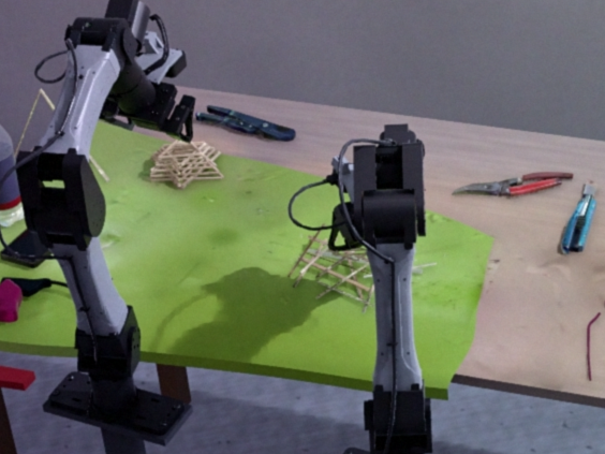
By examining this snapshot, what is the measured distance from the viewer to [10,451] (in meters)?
3.043

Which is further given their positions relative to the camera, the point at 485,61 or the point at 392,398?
the point at 485,61

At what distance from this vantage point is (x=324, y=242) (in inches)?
107.45

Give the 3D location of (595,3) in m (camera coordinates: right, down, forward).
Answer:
(0.594, -0.452, 3.383)

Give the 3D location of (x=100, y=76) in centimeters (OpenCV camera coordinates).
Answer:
(-26.9, -20.0, 222.4)

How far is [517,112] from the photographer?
3616mm

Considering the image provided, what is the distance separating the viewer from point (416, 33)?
3620 mm

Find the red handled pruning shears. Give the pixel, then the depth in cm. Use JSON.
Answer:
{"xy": [477, 189], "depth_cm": 283.2}

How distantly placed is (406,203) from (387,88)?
5.313 feet

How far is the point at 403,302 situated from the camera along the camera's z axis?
2.163 meters

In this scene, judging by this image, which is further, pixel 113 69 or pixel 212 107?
pixel 212 107

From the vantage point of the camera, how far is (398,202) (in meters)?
2.144

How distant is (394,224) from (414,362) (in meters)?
0.183

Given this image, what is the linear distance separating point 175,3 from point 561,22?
940mm

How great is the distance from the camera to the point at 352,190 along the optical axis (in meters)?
2.533

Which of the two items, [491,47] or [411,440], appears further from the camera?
[491,47]

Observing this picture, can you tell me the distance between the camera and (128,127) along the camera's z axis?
2506 millimetres

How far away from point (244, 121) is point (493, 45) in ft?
2.382

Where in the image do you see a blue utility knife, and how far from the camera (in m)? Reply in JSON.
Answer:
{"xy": [584, 218], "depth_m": 2.723}
